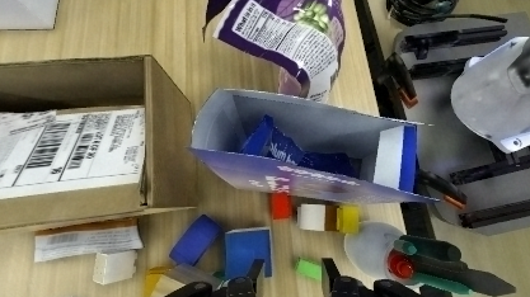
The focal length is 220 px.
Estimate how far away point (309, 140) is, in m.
0.28
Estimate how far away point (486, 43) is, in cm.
45.8
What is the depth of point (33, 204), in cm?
19.2
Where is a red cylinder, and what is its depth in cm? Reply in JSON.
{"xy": [400, 265], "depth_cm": 17.9}
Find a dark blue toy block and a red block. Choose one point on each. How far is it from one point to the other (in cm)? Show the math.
Dark blue toy block: at (196, 240), depth ≈ 26.6 cm
Red block: at (278, 201), depth ≈ 27.7 cm
Difference across the image ≈ 11.0 cm
Depth difference = 27.7 - 26.6 = 1.1 cm
Distance = sqrt(difference across the image^2 + depth difference^2) = sqrt(11.0^2 + 1.1^2) = 11.1 cm
